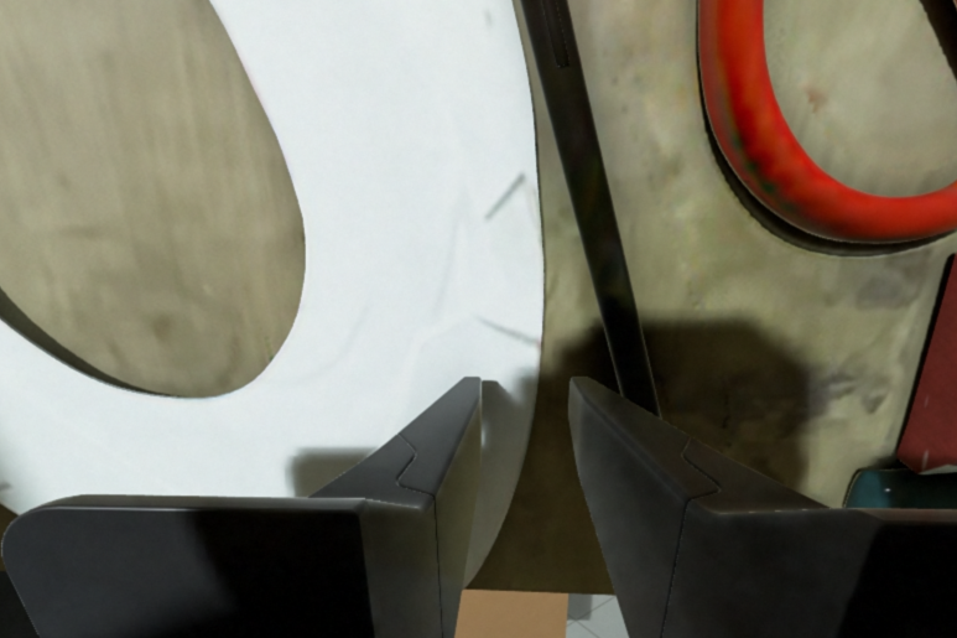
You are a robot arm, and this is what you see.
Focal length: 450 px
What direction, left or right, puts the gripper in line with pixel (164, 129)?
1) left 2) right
1)
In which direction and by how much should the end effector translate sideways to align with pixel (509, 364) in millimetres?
3 mm left
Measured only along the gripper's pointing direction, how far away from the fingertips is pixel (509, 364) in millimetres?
9 mm
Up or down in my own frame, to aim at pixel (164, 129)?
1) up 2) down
1)
